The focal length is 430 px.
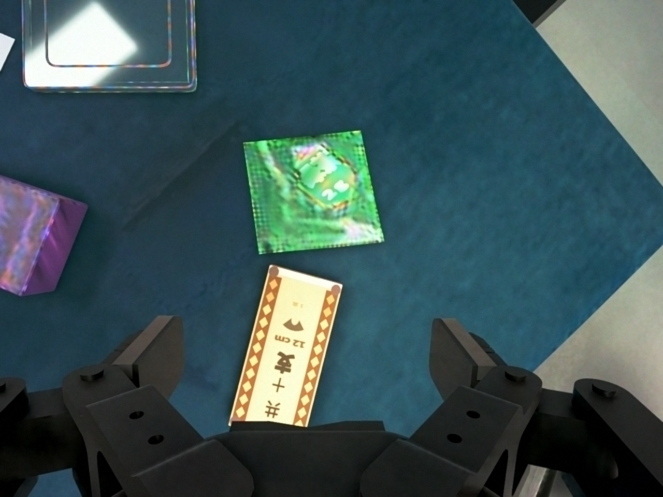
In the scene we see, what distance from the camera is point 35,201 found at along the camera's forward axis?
27.8cm

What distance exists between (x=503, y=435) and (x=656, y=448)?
3.1 cm

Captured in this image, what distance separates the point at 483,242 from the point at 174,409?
31.0 cm

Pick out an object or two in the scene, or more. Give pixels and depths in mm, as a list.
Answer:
- green packet [316, 175]: 330 mm

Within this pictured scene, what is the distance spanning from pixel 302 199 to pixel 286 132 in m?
0.054

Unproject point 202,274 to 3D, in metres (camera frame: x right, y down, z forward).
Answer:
(-0.099, 0.020, 0.326)

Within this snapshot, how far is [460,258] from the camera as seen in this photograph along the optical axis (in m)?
0.346

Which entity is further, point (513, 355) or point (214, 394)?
point (513, 355)

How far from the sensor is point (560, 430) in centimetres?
9.8

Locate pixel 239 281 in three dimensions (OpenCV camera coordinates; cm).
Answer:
(-7.1, 2.6, 32.9)

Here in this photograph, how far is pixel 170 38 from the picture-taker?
316 millimetres

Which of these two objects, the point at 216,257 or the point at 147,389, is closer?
the point at 147,389

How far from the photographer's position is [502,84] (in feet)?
1.150

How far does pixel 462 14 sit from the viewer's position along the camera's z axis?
1.141ft

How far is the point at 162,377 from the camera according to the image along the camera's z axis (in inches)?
4.95

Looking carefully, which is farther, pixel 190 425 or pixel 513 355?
pixel 513 355

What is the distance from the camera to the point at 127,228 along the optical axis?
1.056ft

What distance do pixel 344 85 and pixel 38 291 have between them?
26.8cm
